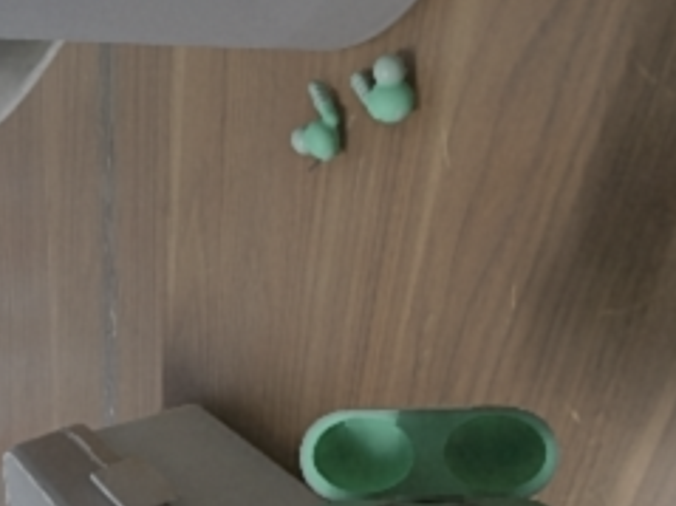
Question: Am I right that the spot at [315, 354] is closer to the camera than the spot at [213, 433], or not?
(1) Yes
(2) No
Answer: 1

Question: Am I right that the spot at [219, 91] is closer to the camera than the spot at [507, 467], or not?
(1) Yes
(2) No
Answer: 2

Question: Am I right that the spot at [43, 490] is closer to the camera than the spot at [41, 360], or not?
(1) No
(2) Yes
Answer: 2

